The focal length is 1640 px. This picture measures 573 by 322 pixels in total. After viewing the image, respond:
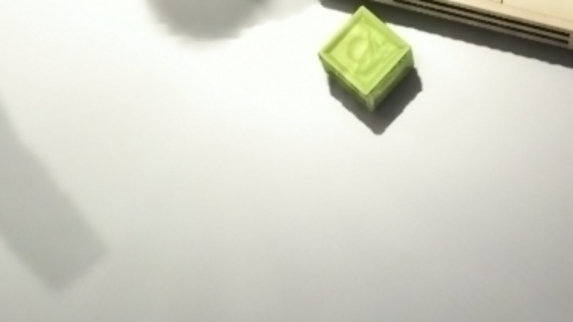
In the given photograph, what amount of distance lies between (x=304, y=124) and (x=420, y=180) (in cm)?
10.7

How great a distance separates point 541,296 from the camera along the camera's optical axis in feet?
4.256

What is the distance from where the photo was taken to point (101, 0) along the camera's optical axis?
1395 mm

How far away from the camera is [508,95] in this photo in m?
1.334

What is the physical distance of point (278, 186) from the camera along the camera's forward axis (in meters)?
1.343

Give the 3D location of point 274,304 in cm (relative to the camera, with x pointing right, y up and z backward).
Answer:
(-1.0, -11.5, -132.4)

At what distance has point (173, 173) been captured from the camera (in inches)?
53.41

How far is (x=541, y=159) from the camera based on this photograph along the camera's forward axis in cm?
131.9

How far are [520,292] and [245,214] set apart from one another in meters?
0.231

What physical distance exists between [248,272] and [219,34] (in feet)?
0.666

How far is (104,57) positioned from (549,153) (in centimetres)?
38.0

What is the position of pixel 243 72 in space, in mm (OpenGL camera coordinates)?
(-36, 74, -1366)

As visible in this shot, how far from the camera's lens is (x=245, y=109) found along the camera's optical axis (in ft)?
4.461

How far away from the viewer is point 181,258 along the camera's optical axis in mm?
1341
